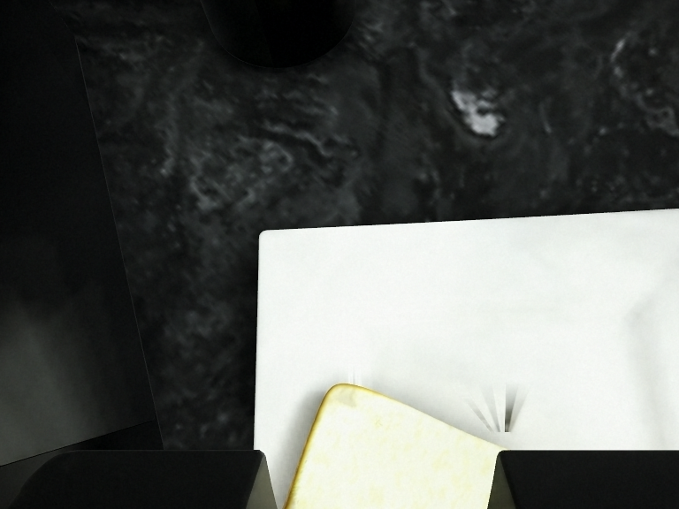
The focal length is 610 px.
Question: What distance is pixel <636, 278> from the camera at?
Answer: Approximately 22.9 cm.

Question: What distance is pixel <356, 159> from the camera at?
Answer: Approximately 27.4 cm.

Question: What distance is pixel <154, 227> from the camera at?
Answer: Approximately 27.1 cm.

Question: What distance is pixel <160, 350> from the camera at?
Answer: Approximately 25.0 cm.

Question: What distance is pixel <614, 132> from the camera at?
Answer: Approximately 26.8 cm.

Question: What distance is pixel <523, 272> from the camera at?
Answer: Approximately 23.3 cm.

